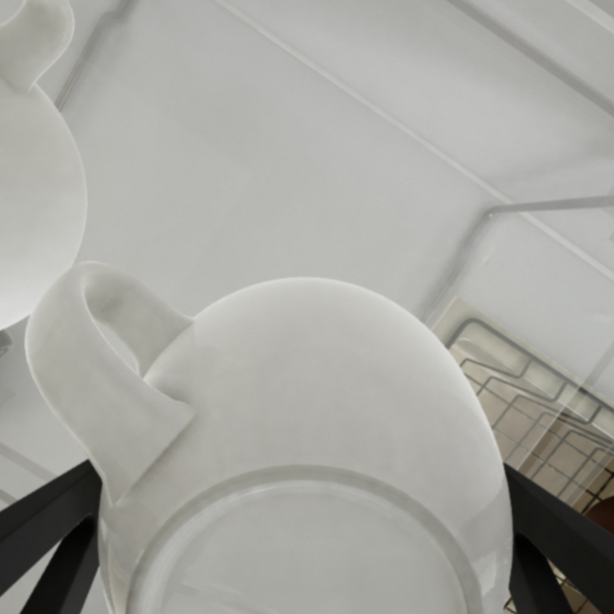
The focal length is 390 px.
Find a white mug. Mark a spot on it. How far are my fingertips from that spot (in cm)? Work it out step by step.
Where the fingertips would meet: pixel (304, 473), depth ≈ 10.1 cm
White mug: pixel (233, 551), depth ≈ 6.2 cm
Ahead = object depth − fingertip depth = 6.2 − 10.1 = -3.9 cm
Right of the fingertips ≈ -1.2 cm
Down from the fingertips ≈ -0.7 cm
Distance = √(ahead² + right² + down²) = √((-3.9)² + (-1.2)² + (-0.7)²) = 4.1 cm
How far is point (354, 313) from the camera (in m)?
0.088
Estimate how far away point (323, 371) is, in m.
0.070
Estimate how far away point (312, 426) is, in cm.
6.4
